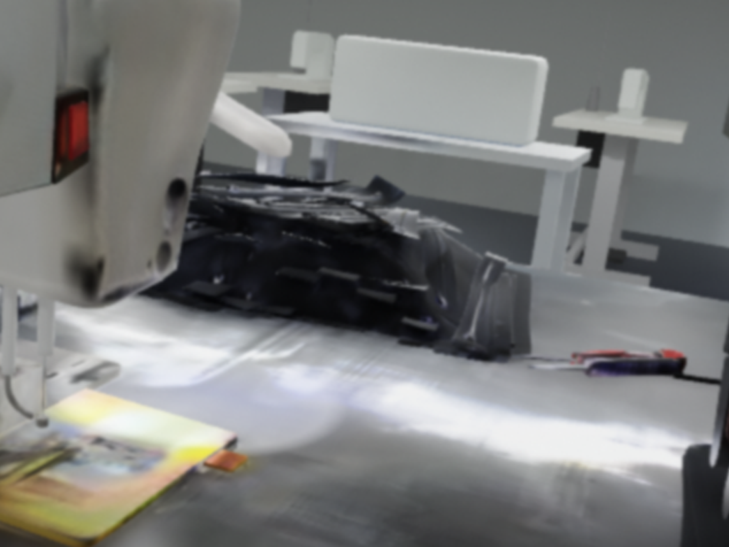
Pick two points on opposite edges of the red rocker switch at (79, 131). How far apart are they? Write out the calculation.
True size ≈ 1.7 cm
Edge pixels: (79, 102), (79, 154)
Size in pixels = 154 - 102 = 52 px
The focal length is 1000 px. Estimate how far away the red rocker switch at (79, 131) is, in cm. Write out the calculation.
Distance from the camera = focal length × true size / size in pixels = 1000 × 1.7 / 52 = 32.7 cm
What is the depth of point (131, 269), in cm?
38.3
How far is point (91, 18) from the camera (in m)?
0.326
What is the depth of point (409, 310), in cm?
68.3
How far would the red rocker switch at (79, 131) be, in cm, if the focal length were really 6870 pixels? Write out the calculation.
Distance from the camera = focal length × true size / size in pixels = 6870 × 1.7 / 52 = 224.6 cm
